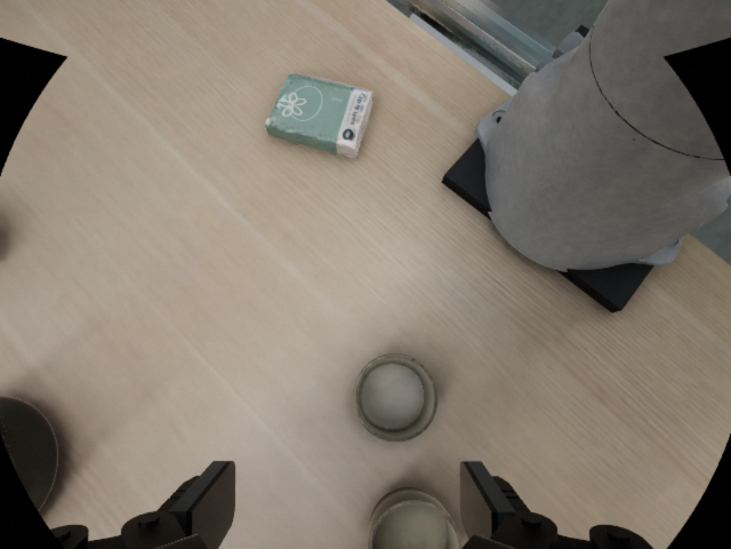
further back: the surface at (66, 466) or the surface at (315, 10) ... the surface at (315, 10)
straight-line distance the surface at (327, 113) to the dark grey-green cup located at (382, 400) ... 236 mm
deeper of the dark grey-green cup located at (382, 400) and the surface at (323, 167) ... the surface at (323, 167)
